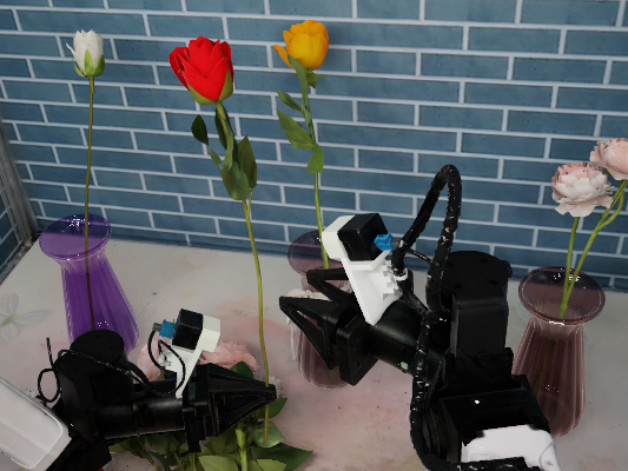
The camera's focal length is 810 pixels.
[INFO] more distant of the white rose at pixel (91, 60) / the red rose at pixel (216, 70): the white rose
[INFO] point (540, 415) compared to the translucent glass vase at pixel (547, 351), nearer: point (540, 415)
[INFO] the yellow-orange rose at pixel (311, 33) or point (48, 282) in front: the yellow-orange rose at pixel (311, 33)
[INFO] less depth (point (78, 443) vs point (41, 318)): point (78, 443)
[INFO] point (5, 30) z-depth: 126 cm
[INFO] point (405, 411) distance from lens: 110 cm
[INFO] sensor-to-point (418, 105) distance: 117 cm
